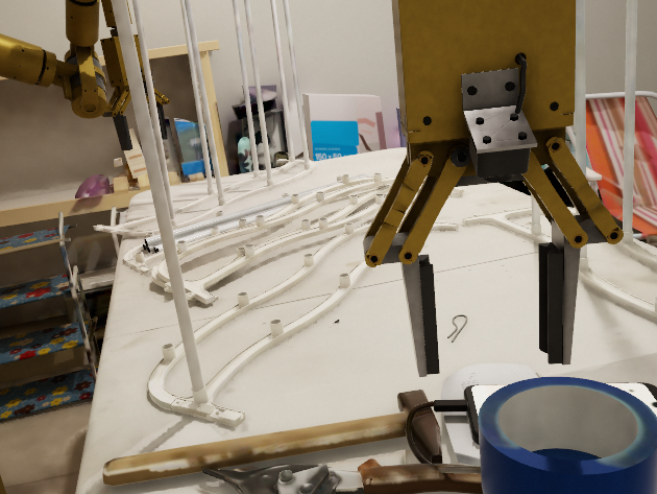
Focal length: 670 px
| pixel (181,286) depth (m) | 0.613 |
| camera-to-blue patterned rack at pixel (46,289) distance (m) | 2.129 |
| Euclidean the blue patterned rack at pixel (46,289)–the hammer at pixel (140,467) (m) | 1.753 |
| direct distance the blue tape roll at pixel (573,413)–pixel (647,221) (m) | 1.913 |
